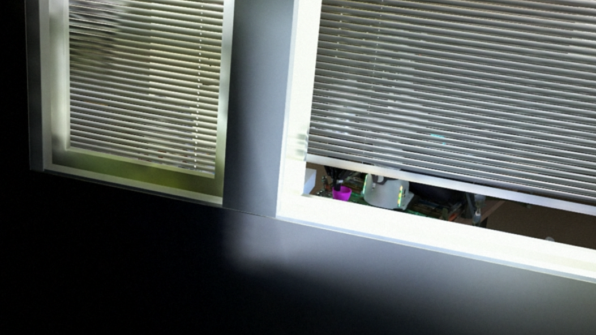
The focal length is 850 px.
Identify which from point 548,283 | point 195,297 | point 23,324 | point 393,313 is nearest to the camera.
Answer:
point 548,283

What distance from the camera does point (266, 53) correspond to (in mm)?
2244

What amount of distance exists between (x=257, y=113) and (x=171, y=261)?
0.557 m

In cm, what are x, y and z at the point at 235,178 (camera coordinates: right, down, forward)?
(-17.5, 3.1, 239.3)

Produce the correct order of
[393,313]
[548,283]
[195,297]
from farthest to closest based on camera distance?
1. [195,297]
2. [393,313]
3. [548,283]

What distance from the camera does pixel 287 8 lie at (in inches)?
86.12

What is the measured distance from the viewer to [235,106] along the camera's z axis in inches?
91.30

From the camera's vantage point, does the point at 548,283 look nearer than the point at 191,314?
Yes

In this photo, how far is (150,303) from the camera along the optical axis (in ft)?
8.588

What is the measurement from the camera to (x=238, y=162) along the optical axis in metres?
2.374

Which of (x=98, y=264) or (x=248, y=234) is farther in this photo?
(x=98, y=264)

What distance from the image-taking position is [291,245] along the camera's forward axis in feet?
7.917

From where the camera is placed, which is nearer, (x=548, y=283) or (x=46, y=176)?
(x=548, y=283)

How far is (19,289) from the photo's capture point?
274.2 centimetres

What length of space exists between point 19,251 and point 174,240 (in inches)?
21.41

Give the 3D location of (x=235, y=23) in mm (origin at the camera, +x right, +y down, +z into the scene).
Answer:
(-165, -379, 2240)

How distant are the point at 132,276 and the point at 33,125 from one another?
54.1cm

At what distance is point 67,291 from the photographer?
269.1 cm

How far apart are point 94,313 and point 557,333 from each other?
4.600ft

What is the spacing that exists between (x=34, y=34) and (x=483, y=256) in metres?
1.395

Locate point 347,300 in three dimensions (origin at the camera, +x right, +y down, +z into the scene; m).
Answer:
(0.142, 0.378, 2.421)

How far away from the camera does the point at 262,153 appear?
2.343 metres

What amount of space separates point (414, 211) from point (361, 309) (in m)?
0.851
